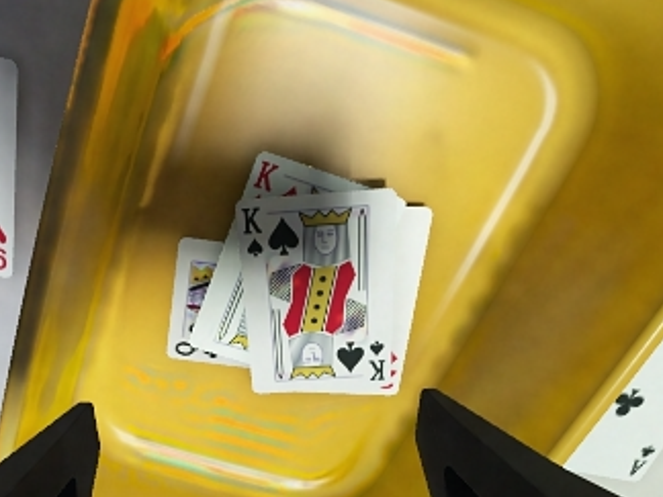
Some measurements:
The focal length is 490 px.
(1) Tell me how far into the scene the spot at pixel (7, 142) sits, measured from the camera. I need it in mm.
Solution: Close to 157 millimetres.
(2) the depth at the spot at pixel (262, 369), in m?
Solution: 0.202 metres, roughly.
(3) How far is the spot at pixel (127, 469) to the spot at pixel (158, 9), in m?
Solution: Close to 0.195 metres.
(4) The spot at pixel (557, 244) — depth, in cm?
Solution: It's roughly 18.6 centimetres from the lens.
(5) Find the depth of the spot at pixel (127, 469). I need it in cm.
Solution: That's 21.5 centimetres.
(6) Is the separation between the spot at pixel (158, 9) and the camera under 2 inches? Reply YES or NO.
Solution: NO.
